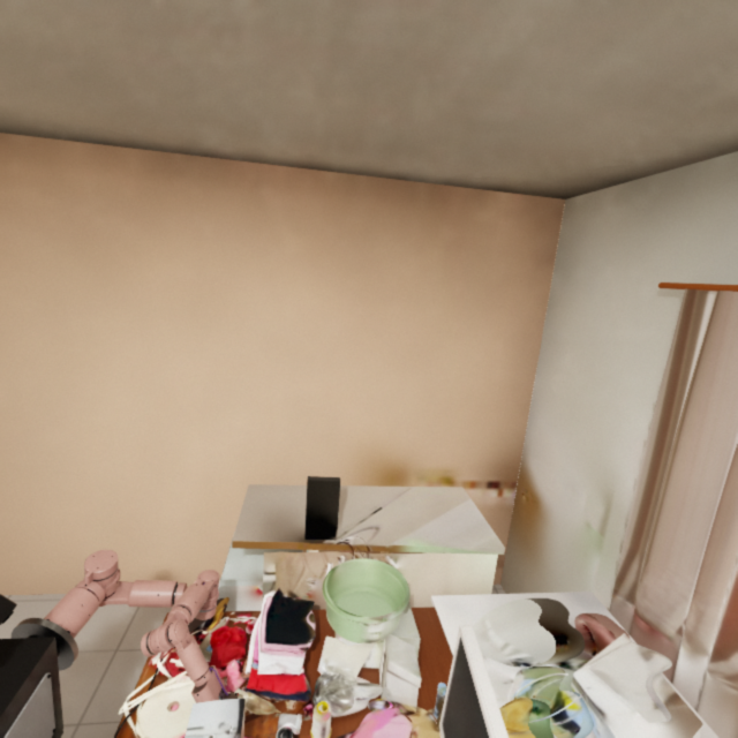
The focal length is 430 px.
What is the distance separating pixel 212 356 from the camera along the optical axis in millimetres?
2533

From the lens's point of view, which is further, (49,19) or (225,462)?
(225,462)

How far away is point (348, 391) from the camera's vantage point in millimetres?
2690

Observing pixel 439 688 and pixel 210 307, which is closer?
pixel 439 688

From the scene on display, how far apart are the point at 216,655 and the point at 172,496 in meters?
1.54

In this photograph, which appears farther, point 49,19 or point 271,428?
point 271,428

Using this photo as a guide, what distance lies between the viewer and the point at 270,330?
2543 mm

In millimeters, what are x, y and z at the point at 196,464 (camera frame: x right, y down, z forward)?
(-1072, 591, 2665)

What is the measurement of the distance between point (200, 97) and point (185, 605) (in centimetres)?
161.2

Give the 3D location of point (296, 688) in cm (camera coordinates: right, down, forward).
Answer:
(-21.0, 93.3, 125.0)

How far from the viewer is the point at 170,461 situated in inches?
103.94

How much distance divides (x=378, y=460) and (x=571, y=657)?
1.54 metres

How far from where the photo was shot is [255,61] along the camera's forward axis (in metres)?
1.18

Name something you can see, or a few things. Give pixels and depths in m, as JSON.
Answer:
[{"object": "computer monitor", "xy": [471, 684], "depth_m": 0.969}, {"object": "green plastic basin", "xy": [379, 594], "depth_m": 1.556}, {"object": "cream thread spool", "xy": [319, 728], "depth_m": 1.163}, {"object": "white box", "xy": [624, 693], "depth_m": 1.291}]

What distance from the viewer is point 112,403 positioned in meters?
2.52

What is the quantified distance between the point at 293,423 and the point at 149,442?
0.87 metres

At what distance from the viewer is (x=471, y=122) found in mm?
1494

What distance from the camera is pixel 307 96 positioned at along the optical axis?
1.39 metres
